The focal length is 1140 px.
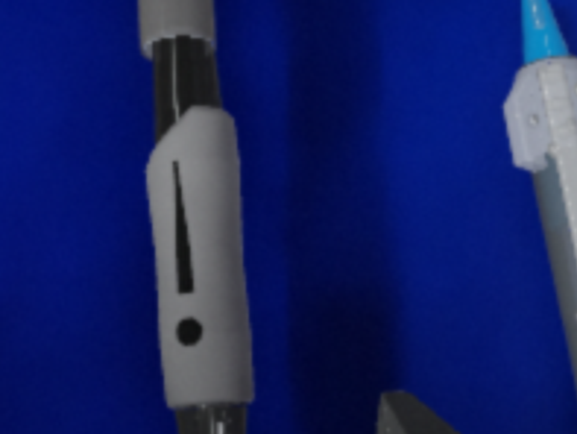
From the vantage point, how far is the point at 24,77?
0.549 ft

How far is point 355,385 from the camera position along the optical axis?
0.162 meters

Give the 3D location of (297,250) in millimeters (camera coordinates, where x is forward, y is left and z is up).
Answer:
(166, -1, -5)

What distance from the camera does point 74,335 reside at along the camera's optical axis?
15.9cm

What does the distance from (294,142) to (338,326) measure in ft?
0.091

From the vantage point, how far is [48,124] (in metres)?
0.166

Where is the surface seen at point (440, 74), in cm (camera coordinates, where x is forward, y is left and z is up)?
(17.5, -2.3, 2.2)

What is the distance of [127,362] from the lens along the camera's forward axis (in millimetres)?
159

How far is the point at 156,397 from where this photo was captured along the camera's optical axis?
0.519ft

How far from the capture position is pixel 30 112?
166 millimetres

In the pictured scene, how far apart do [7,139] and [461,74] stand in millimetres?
69

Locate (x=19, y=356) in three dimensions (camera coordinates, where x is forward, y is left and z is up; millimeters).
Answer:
(157, 37, -19)

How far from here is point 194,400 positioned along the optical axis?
13.4 cm

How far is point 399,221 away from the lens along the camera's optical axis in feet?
0.552
